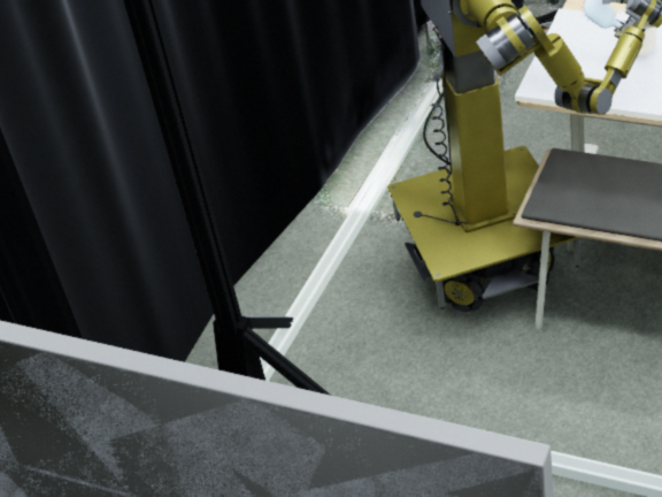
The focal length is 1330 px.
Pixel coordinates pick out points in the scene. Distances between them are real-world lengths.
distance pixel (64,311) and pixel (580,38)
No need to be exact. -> 7 ft
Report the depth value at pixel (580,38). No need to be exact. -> 14 ft
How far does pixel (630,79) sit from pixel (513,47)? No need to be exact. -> 3 ft
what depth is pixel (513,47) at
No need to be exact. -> 11 ft
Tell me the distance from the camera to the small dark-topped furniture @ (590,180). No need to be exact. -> 13 ft
